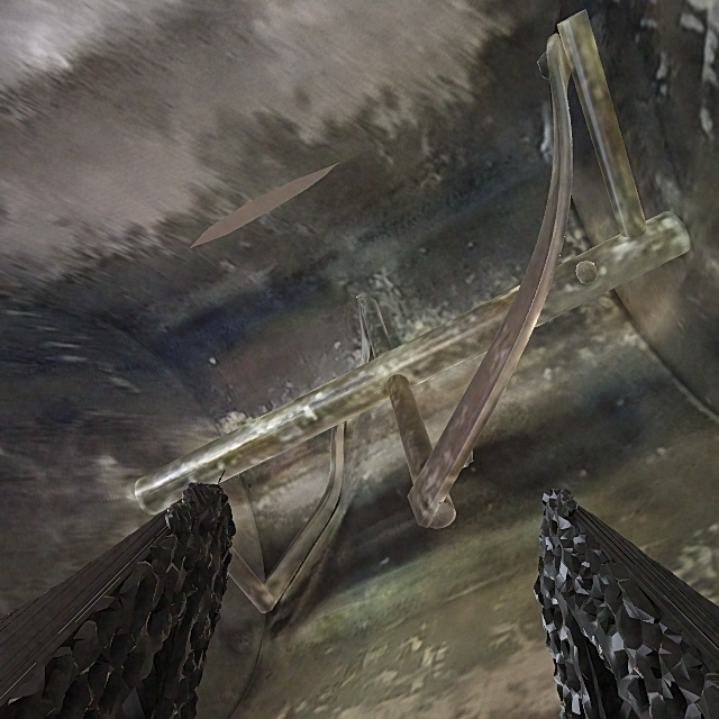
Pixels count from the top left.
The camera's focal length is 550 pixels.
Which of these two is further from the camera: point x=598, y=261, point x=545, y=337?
point x=545, y=337
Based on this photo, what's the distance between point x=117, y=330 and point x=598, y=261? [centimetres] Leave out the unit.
43.3
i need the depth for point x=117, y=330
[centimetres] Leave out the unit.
53.3
